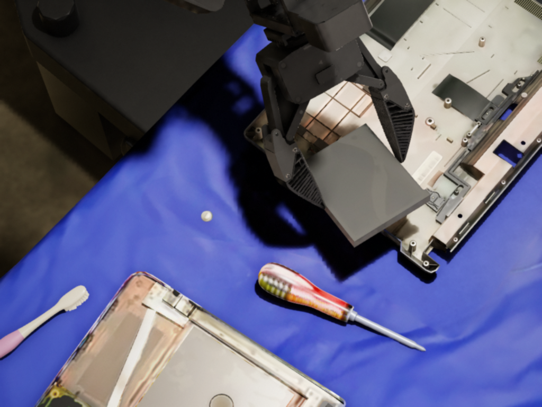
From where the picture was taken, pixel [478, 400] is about 1.36 m away.
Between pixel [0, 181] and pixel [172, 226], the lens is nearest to pixel [172, 226].
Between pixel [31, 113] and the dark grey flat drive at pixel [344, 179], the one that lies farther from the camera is pixel [31, 113].
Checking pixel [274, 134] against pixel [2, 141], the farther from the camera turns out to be pixel [2, 141].
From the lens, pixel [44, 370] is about 1.39 m away.
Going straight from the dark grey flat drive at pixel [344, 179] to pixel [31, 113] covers 1.06 m.
